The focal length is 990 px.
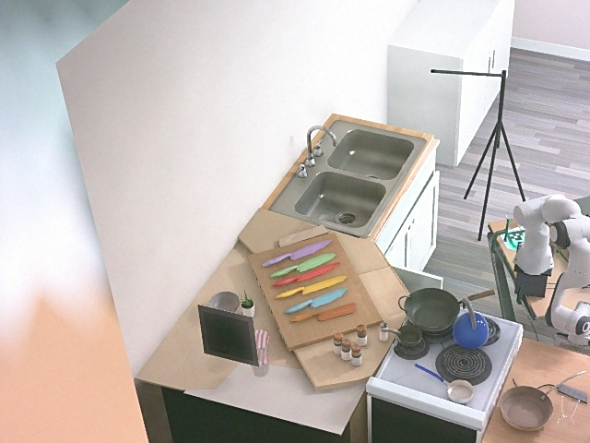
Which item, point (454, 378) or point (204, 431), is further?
point (204, 431)

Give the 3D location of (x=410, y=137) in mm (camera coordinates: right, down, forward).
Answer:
(639, -466, 5478)

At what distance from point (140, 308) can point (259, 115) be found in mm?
1179

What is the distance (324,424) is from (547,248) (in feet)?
4.39

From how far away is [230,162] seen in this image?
4636 millimetres

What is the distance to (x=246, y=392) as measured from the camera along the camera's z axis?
418.9 cm

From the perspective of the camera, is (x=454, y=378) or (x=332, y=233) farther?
(x=332, y=233)

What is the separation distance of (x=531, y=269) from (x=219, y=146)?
154.1cm

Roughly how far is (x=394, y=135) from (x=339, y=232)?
856 millimetres

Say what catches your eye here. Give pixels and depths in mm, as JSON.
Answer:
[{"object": "sink cabinet door", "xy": [428, 220], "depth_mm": 5694}, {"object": "blue kettle", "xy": [465, 340], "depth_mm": 4180}, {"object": "blue knife", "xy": [320, 303], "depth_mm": 4480}, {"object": "small pan", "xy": [457, 389], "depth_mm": 4063}, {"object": "brown frying pan", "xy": [519, 404], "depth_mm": 4021}, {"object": "large wooden cutting board", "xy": [312, 335], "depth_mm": 4340}]

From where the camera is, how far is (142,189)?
3964 mm

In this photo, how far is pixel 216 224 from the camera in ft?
15.29

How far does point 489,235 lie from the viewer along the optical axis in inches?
199.24

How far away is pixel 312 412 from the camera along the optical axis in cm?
409.1

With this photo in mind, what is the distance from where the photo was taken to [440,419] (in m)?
3.99

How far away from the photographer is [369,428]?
13.920ft

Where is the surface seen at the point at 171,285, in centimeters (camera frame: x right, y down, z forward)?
(-54.6, 28.4, 439.8)

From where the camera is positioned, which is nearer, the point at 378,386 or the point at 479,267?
the point at 378,386
